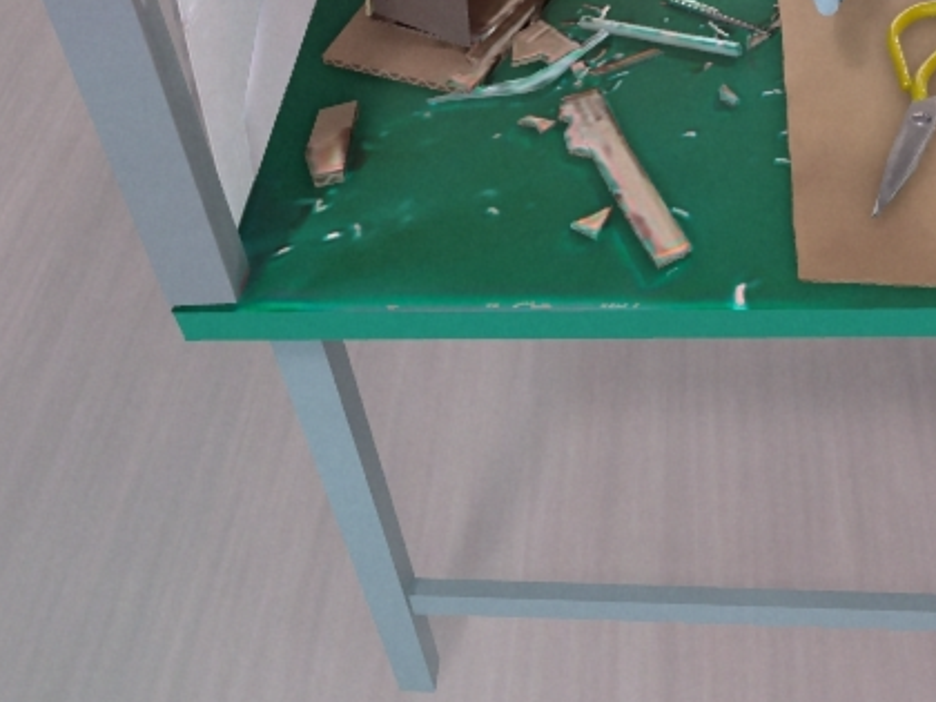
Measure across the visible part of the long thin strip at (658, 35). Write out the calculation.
Real span ≈ 13.4 cm
Edges: (579, 21), (741, 50)
Span in pixels = sqrt((741 - 579)^2 + (50 - 21)^2) = 165 px
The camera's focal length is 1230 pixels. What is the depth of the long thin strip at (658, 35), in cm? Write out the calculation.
Distance = focal length * real span / span in pixels = 1230 * 13.4 / 165 = 99.9 cm
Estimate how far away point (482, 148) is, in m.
0.92
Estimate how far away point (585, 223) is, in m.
0.85
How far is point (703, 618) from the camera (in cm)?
125.2
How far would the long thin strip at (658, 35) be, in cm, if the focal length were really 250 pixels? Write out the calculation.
Distance = focal length * real span / span in pixels = 250 * 13.4 / 165 = 20.3 cm
